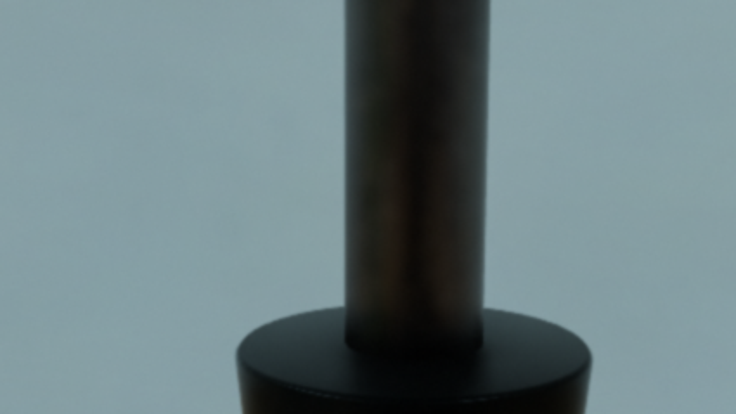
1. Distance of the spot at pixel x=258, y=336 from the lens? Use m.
0.084 meters
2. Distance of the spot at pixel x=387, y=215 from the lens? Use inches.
3.0 inches
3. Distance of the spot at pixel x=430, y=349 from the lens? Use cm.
7.6 centimeters
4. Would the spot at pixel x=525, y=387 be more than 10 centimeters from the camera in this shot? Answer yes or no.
No
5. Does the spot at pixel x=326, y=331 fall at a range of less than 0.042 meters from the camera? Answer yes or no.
No
